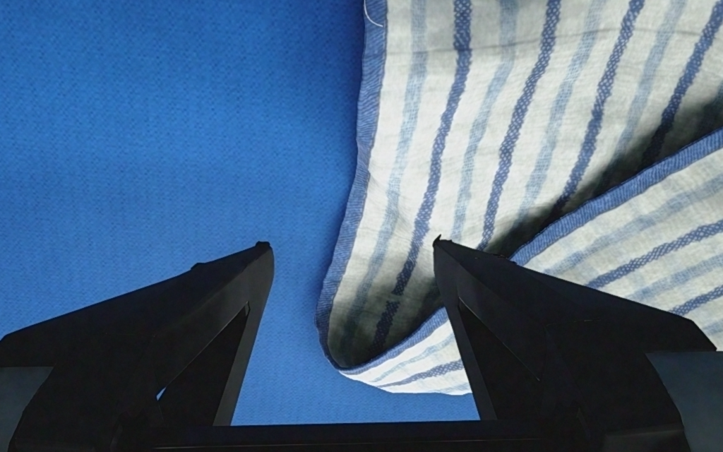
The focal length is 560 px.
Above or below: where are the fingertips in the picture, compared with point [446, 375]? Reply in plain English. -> In the picture, the fingertips are above point [446, 375].
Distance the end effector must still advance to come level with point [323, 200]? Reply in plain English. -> 45 millimetres or so.
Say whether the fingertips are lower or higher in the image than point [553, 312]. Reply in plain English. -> The fingertips are higher in the image.
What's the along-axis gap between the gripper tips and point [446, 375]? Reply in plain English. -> 25 millimetres more.
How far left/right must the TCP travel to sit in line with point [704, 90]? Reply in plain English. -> 114 millimetres to the right, approximately.
